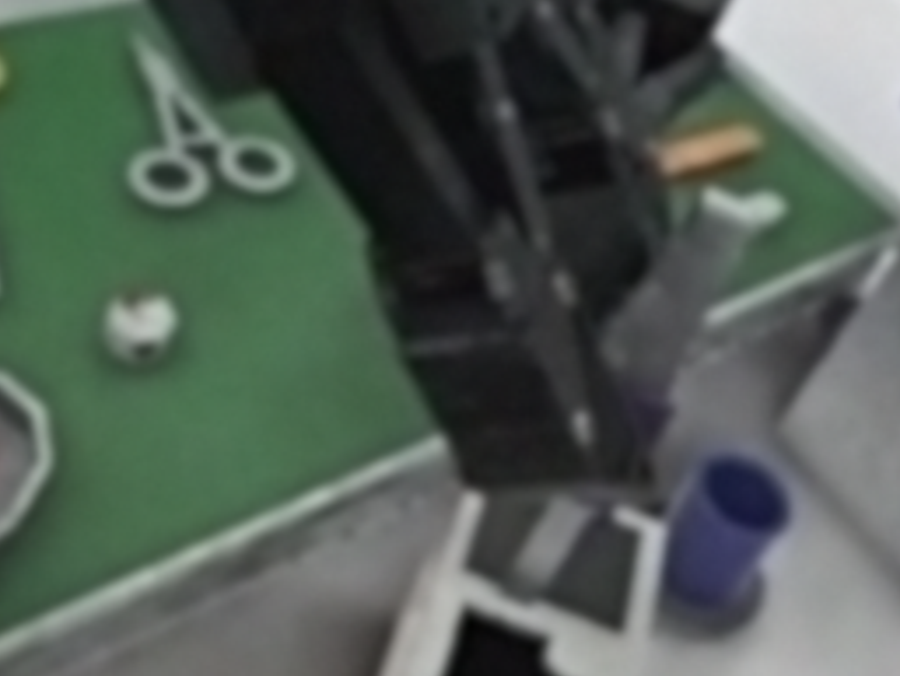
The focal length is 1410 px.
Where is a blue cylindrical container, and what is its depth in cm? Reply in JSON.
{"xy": [754, 509], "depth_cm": 51.1}
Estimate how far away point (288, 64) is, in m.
0.222
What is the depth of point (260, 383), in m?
0.442
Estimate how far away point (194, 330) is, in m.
0.451
